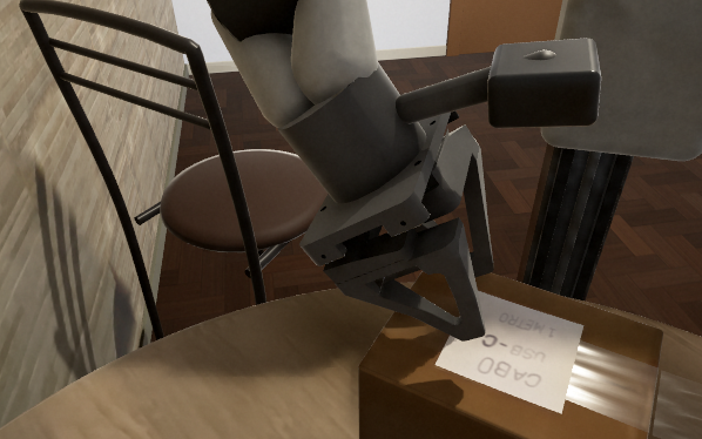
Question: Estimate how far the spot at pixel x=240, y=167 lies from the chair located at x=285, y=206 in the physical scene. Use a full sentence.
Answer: The actual distance between the chair located at x=285, y=206 and the spot at pixel x=240, y=167 is close to 20 cm.

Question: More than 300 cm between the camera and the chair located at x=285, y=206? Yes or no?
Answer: No.

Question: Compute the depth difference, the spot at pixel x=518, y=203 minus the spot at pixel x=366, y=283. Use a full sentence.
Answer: In this image, the spot at pixel x=518, y=203 is behind the spot at pixel x=366, y=283 by roughly 170 cm.

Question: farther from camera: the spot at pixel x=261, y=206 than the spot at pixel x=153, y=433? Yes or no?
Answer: Yes.

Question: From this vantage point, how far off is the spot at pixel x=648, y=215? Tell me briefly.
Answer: The depth of the spot at pixel x=648, y=215 is 190 cm.

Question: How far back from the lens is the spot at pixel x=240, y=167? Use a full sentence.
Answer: The estimated depth of the spot at pixel x=240, y=167 from the camera is 131 cm.

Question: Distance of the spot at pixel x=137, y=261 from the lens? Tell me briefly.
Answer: The depth of the spot at pixel x=137, y=261 is 129 cm.

